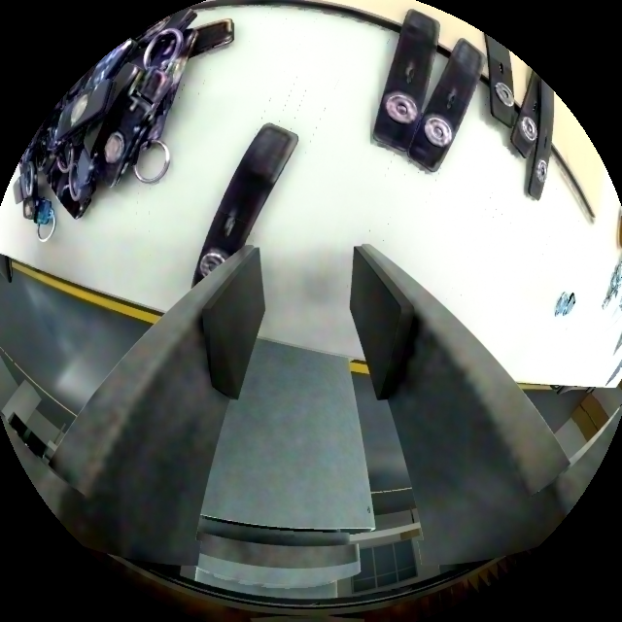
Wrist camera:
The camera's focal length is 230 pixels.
Say the depth of the black strap clip at (109, 161). (Unit: cm) No need to be exact. Leave out the unit. 6
Is the point at (191, 436) in excess of 1 cm from the lens? Return a boolean. True
What depth would a depth sensor at the camera report for the point at (295, 380)? (Unit: cm) No need to be exact. Leave out the unit. 16
Not the pixel distance, the real one: how far is the black strap clip at (109, 161) from the point at (364, 154)? (Unit: cm) No need to be exact. Leave out the unit. 12
Estimate the true distance between the point at (332, 422) and the point at (295, 380). (Unit: cm) No need to be exact. Leave out the unit. 4
Depth of the point at (75, 288) from the viewer? (Unit: cm) No need to be exact. Leave out the unit. 89
What's the z-distance of the point at (471, 263) from the camera? (Unit: cm) No need to be exact. Leave out the unit. 11
